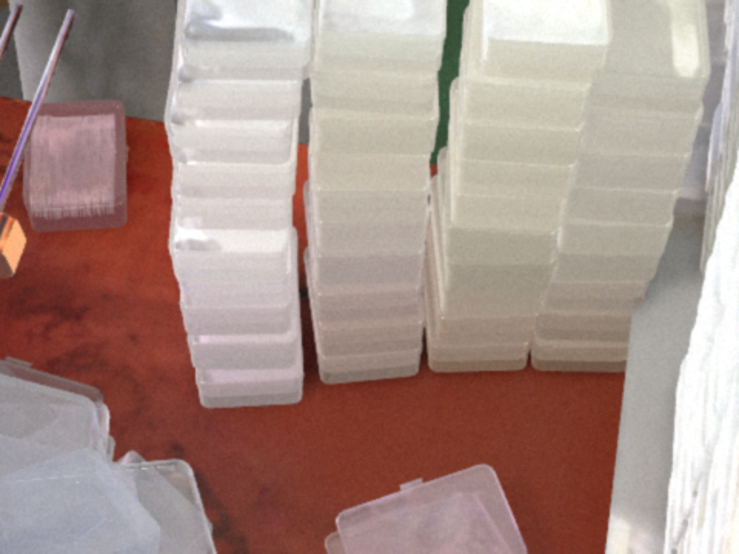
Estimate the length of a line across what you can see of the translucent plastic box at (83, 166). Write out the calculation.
True size ~ 6.1 cm
Opposite edges: (23, 166), (125, 166)
Size in the image = 125 - 23 = 102 px
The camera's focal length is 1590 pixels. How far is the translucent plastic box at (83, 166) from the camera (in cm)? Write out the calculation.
Distance from the camera = focal length * true size / size in the image = 1590 * 6.1 / 102 = 95.1 cm
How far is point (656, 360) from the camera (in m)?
0.852
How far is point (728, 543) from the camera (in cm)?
47.4
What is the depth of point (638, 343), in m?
0.859
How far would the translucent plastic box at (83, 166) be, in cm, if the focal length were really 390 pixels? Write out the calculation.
Distance from the camera = focal length * true size / size in the image = 390 * 6.1 / 102 = 23.3 cm
